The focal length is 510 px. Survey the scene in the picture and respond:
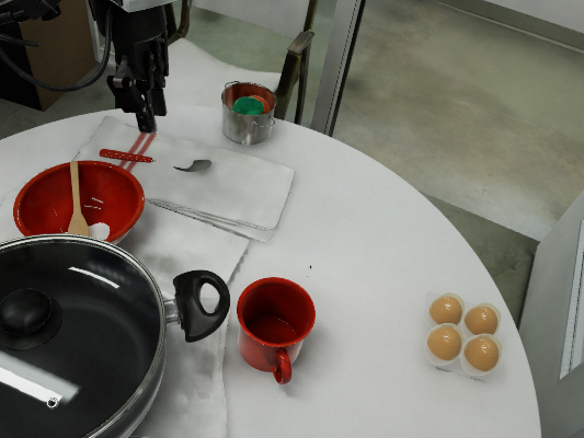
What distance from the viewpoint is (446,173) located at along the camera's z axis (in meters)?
2.012

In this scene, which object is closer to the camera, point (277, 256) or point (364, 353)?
point (364, 353)

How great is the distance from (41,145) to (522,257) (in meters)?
1.557

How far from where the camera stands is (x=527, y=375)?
2.165 feet

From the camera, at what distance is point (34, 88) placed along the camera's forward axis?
183.7 centimetres

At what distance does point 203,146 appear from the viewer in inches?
33.34

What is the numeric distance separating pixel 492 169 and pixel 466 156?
117mm

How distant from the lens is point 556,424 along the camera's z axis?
3.405 feet

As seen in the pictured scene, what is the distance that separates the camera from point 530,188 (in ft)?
6.641

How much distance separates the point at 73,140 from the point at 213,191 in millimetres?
253

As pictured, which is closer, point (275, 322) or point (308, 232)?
point (275, 322)

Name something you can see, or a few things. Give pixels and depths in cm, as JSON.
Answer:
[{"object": "small silver pot", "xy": [248, 124], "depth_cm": 84.3}, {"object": "red mug", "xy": [265, 321], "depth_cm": 65.7}, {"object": "wooden utensil", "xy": [82, 229], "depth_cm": 69.3}, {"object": "white towel", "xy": [232, 184], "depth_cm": 80.5}, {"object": "black pot", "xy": [197, 324], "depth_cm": 52.5}]

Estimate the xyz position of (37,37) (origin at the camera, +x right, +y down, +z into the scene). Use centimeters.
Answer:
(-87.3, -62.3, 175.0)

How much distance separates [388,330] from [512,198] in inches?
59.07

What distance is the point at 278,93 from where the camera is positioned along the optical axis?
4.691ft

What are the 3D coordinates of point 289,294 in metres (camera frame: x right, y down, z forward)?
(-0.003, 0.091, 0.618)

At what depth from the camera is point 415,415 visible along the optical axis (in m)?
0.603

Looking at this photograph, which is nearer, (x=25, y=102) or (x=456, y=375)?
(x=456, y=375)
